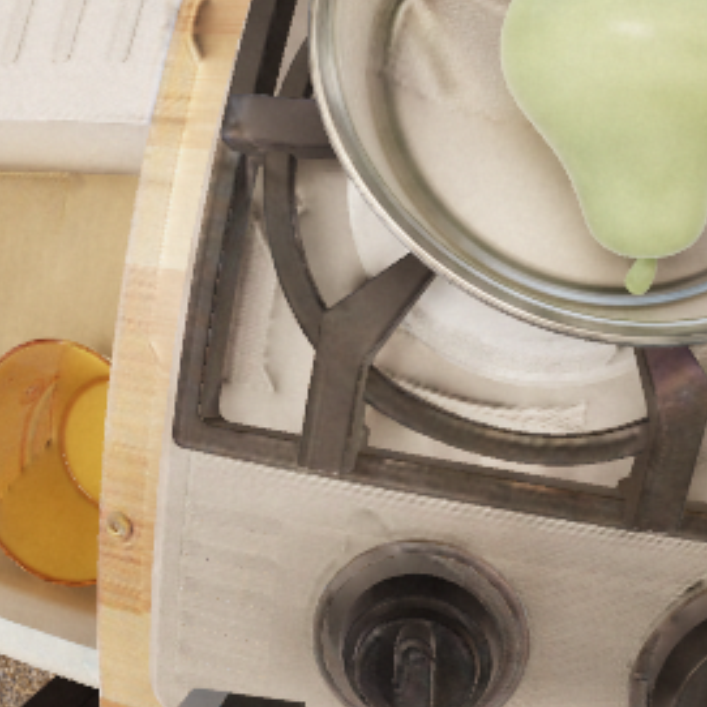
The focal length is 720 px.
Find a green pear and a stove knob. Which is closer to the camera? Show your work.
Green pear: at (624, 87), depth ≈ 8.5 cm
Stove knob: at (447, 650), depth ≈ 14.2 cm
Comparison: 8.5 < 14.2
Closer: green pear
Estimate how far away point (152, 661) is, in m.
0.164
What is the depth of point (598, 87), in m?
0.086
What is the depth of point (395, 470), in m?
0.141
